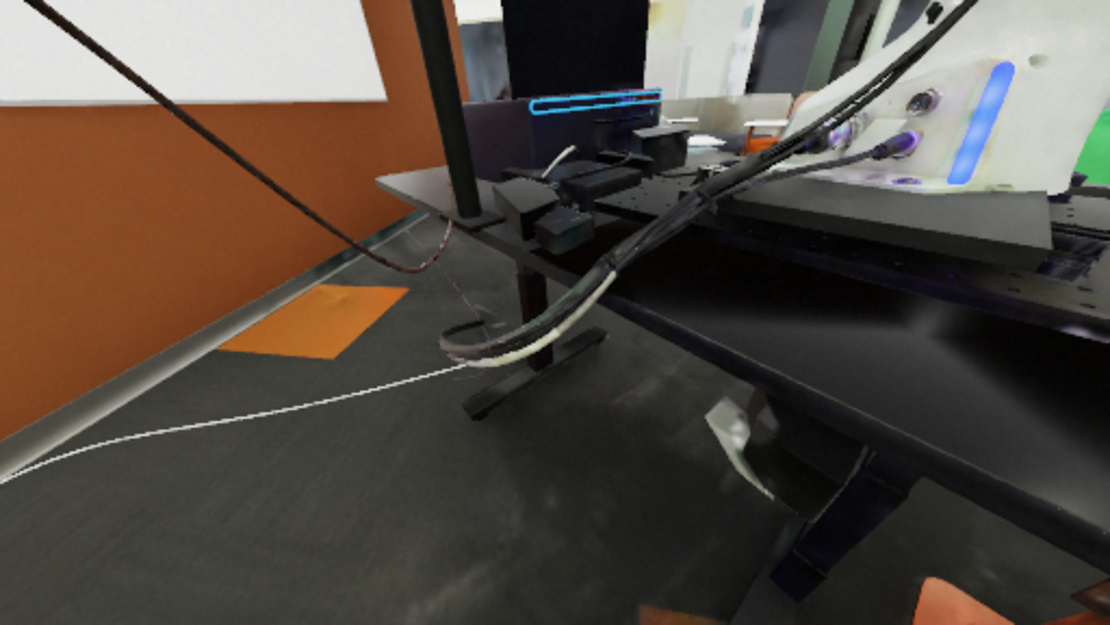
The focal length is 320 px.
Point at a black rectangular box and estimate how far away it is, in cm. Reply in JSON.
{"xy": [519, 194], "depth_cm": 38.6}
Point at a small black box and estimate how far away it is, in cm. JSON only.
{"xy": [558, 226], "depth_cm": 30.4}
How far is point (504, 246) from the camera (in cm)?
34.8
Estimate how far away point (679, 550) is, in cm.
72.9
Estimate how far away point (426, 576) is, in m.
0.71
